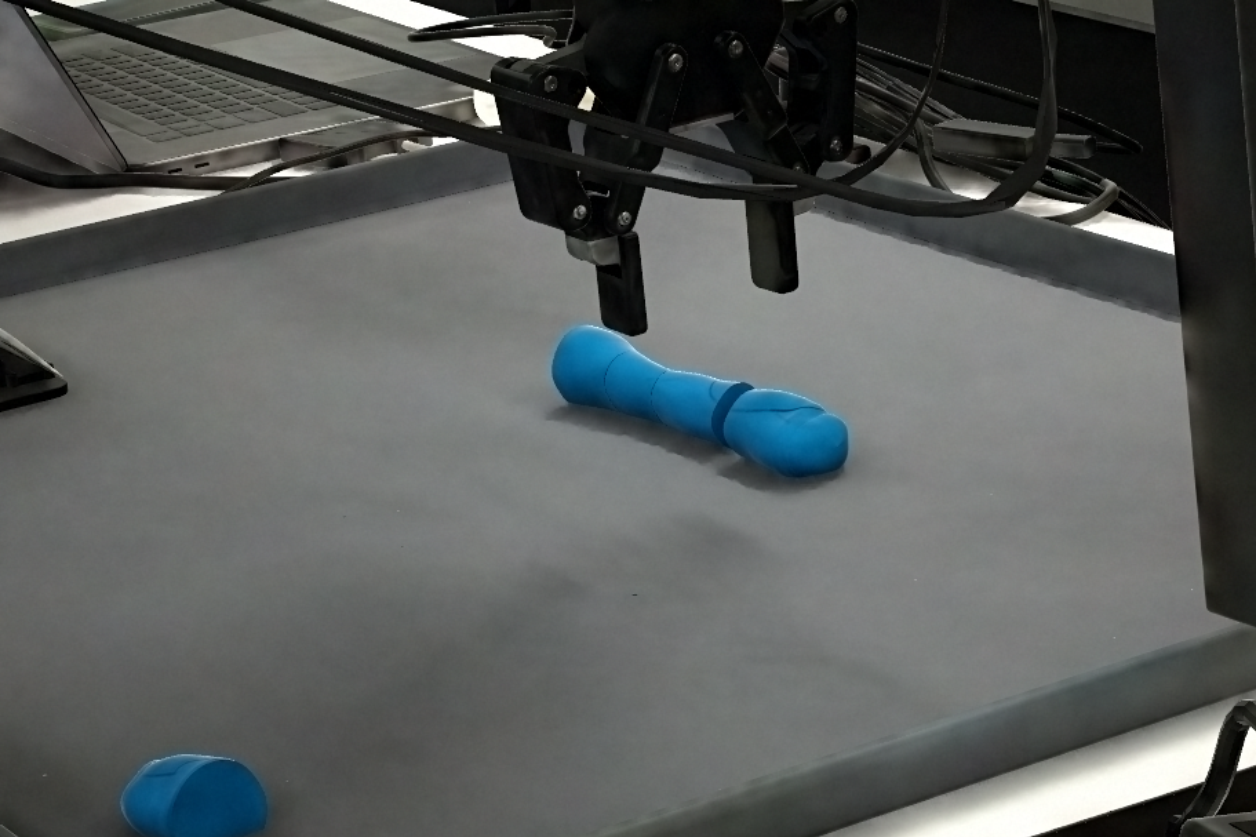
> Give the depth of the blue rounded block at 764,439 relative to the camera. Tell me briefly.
Roughly 1.48 meters.
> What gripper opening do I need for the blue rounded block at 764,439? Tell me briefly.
0.03 meters or so.
